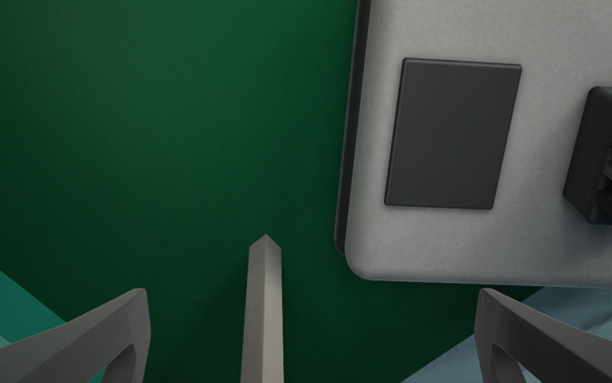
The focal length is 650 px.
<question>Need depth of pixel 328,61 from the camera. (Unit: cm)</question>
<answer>Its depth is about 99.7 centimeters.</answer>
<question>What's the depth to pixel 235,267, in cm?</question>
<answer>114.4 centimeters or so.</answer>
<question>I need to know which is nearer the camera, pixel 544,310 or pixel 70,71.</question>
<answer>Pixel 70,71.</answer>
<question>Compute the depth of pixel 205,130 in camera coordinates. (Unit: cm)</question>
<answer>Around 103.5 centimeters.</answer>
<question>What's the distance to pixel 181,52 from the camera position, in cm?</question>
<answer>Maybe 98.2 centimeters.</answer>
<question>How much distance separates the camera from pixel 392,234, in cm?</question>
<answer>About 90.1 centimeters.</answer>
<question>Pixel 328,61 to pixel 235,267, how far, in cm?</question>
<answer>approx 39.6 centimeters</answer>
